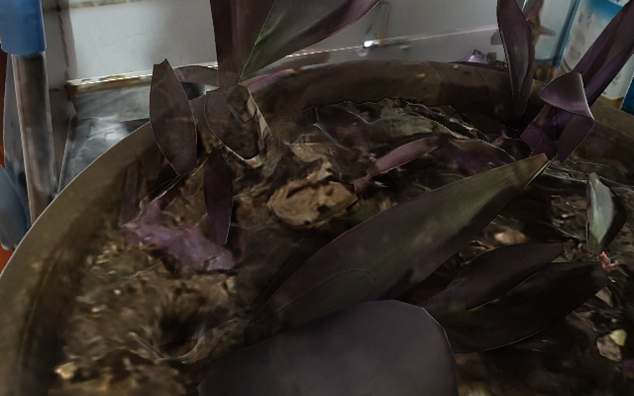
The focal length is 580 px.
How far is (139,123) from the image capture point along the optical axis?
0.48m

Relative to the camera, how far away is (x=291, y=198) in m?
0.22

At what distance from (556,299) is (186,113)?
5.55 inches

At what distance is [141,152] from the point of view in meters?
0.23

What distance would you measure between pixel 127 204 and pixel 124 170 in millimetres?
14

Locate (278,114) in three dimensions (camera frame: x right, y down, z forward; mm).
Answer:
(-17, -38, 265)

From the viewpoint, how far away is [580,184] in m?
0.23

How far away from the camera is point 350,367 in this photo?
0.418 ft

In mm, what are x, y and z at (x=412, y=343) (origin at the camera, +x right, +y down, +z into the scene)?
(19, 29, 116)

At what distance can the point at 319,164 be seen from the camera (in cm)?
23.4

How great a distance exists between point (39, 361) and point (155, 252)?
0.180 feet

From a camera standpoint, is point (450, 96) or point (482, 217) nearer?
point (482, 217)

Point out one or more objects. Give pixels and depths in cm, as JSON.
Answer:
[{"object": "soil", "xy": [195, 319], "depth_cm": 20.5}, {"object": "purple plants", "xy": [357, 328], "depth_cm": 13.2}]

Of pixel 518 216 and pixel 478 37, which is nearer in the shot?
pixel 518 216

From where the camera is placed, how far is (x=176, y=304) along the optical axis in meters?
0.20

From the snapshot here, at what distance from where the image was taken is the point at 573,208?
22.5cm

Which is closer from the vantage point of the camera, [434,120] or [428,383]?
[428,383]

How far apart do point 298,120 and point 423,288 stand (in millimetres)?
103
